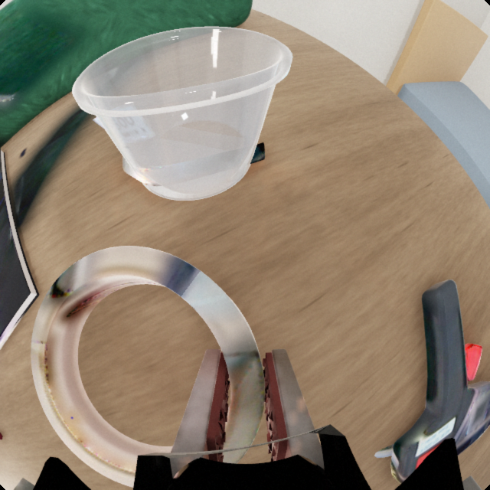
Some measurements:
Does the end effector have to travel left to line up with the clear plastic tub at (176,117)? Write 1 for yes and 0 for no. 1
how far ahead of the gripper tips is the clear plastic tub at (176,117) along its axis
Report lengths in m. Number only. 0.007
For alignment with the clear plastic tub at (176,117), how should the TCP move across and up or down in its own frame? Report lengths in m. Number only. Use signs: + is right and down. (-0.025, -0.093)
